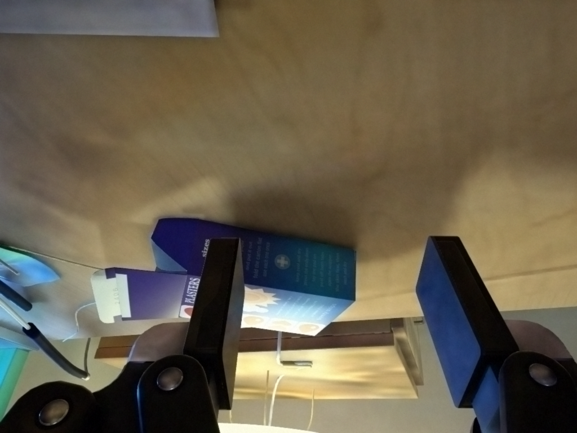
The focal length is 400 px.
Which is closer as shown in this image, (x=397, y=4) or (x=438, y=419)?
(x=397, y=4)

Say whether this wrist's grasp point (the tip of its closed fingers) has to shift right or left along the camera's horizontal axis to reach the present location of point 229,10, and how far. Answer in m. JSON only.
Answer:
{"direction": "left", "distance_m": 0.031}

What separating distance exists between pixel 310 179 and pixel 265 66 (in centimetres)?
6.6

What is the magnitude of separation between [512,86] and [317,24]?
0.246 ft

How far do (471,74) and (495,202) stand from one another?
0.278ft

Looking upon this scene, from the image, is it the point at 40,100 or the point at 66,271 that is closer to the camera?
the point at 40,100

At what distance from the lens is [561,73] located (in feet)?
0.462

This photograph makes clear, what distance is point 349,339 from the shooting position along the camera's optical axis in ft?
1.977

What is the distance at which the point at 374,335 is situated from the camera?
1.944 ft

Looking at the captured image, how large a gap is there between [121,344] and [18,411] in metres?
0.749

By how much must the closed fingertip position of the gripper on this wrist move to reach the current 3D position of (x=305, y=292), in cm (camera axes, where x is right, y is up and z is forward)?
(-0.3, -3.2, 11.0)

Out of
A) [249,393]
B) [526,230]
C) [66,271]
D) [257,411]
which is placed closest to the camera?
[526,230]

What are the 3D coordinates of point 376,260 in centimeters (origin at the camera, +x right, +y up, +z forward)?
(5.7, -2.8, 26.3)

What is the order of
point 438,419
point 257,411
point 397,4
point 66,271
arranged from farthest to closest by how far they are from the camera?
point 257,411, point 438,419, point 66,271, point 397,4

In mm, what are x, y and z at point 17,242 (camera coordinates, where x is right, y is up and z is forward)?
(-181, -17, 269)

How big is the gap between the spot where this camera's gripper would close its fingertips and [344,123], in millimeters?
69

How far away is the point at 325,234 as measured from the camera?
239 millimetres

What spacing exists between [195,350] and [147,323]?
13.69 inches

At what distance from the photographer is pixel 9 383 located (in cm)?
44.4

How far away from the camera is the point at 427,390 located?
1083mm

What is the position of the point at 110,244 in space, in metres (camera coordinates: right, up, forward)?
(-0.116, -0.018, 0.264)

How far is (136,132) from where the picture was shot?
176 mm

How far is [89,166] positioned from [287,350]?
49.8cm

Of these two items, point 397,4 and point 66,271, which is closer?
point 397,4

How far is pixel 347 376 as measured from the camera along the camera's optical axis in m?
0.750

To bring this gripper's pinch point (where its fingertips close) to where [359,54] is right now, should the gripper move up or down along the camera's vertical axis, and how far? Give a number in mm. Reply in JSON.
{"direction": "up", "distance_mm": 67}

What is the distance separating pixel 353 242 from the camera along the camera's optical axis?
0.803 feet
